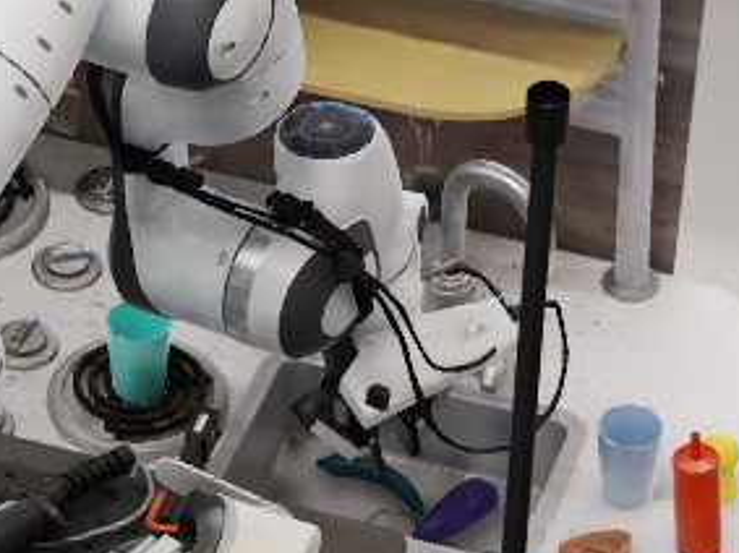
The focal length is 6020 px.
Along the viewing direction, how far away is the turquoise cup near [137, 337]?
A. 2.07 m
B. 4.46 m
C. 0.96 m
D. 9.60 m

B

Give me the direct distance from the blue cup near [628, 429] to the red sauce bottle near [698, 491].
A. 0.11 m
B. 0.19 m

A

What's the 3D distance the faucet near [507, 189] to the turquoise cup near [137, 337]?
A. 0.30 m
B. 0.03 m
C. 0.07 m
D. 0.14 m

A

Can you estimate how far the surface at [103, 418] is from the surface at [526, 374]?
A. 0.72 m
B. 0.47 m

A

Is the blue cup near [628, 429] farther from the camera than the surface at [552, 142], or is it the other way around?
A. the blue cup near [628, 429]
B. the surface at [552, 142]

A

